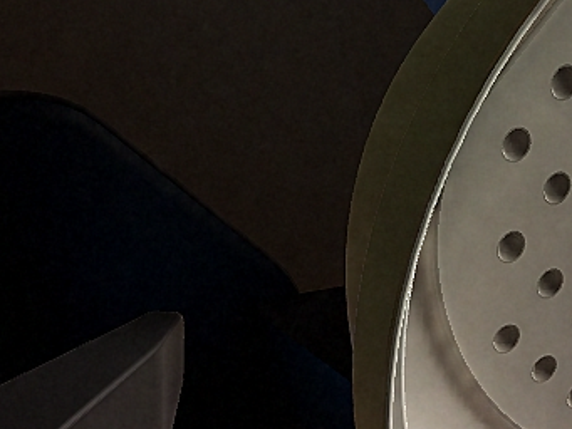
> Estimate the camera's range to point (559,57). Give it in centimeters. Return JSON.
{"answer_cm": 15.8}
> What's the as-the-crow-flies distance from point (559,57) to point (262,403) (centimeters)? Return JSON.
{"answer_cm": 79.9}
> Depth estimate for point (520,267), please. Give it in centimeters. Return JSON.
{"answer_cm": 17.3}
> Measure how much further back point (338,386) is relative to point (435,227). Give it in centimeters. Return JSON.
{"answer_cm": 56.2}
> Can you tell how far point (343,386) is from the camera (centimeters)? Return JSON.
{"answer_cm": 71.3}
